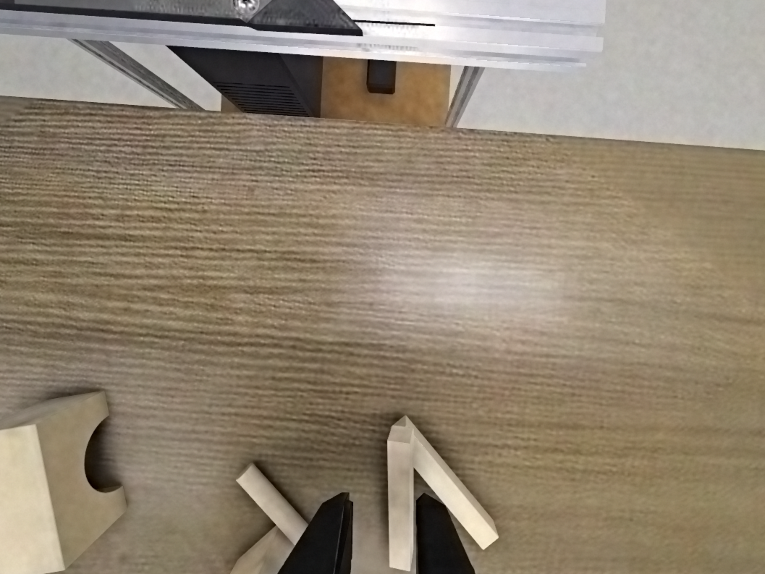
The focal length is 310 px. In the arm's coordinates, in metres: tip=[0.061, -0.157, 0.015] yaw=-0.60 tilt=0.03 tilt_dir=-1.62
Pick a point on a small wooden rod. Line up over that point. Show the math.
Small wooden rod: at (283, 517)
Spot straight below the gripper: (387, 463)
Gap right in the picture: about -0.049 m
Gap up in the picture: about -0.019 m
Picture right, in the arm's axes = (cos(yaw), sin(yaw)) = (cos(-0.60), sin(-0.60)) = (0.825, -0.565)
Picture up, in the arm's axes = (-sin(yaw), cos(yaw)) = (0.565, 0.825)
Move = gap right * picture right + gap up * picture up = -0.049 * (0.825, -0.565) + (-0.019) * (0.565, 0.825) = (-0.051, 0.012) m
Goal = tip + move = (0.061, -0.157) + (-0.051, 0.012) = (0.010, -0.145) m
Length of the move = sqrt((-0.051)^2 + 0.012^2) = 0.052 m
Already lined up (within 0.02 m)? 0.052 >= 0.02, so no
